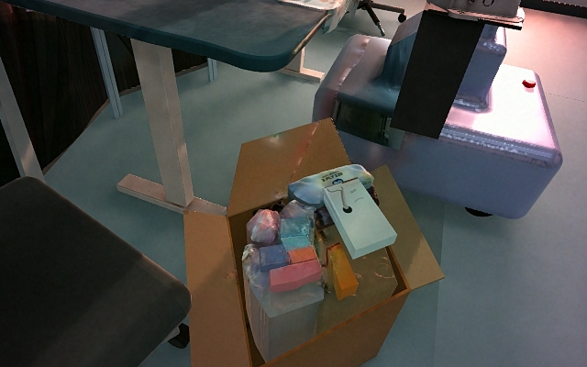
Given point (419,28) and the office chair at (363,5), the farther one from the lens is the office chair at (363,5).
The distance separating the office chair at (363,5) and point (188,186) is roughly 202.7 centimetres.
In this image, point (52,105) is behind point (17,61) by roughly 17.2 centimetres.
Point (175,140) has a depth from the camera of 110.0 centimetres.
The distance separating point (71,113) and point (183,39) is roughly 85.5 centimetres.
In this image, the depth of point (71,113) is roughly 133.2 centimetres.
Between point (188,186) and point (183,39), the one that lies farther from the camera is point (188,186).
